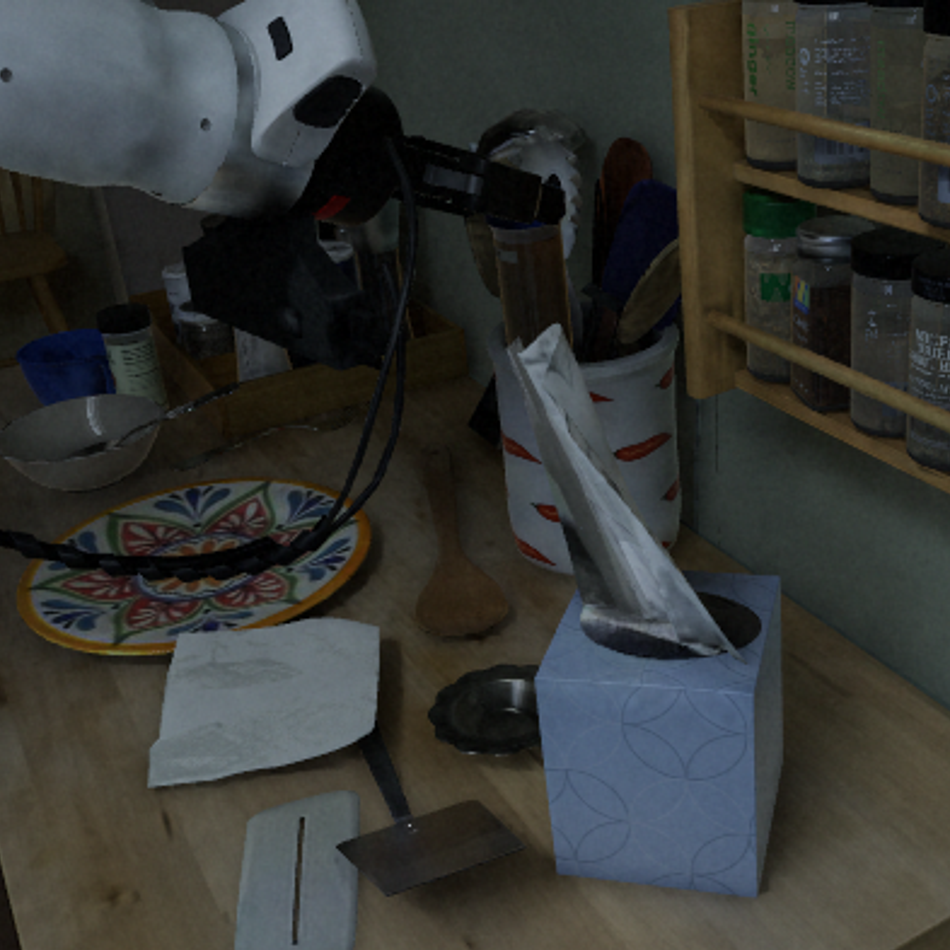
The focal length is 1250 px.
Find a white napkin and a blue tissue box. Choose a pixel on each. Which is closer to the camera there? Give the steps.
White napkin: pixel (209, 692), depth ≈ 82.2 cm
Blue tissue box: pixel (629, 757), depth ≈ 63.8 cm
Compare the depths: 63.8 < 82.2
Answer: blue tissue box
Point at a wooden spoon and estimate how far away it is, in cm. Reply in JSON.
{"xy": [458, 593], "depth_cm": 93.9}
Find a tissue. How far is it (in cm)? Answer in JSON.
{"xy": [591, 484], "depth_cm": 62.7}
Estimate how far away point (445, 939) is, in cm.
64.9
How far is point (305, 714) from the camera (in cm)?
79.3
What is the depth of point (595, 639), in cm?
65.3
